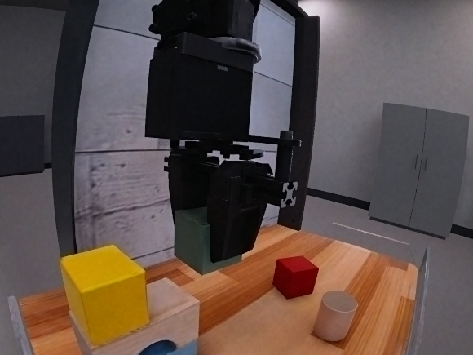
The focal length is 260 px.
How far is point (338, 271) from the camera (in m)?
0.280
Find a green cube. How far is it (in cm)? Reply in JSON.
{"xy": [196, 244], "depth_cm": 13.4}
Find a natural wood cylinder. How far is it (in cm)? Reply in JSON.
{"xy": [333, 313], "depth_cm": 16.3}
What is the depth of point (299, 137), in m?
0.388
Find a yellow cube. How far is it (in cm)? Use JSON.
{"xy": [117, 280], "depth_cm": 8.9}
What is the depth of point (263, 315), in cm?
20.1
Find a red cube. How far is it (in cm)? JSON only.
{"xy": [295, 276], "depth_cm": 21.9}
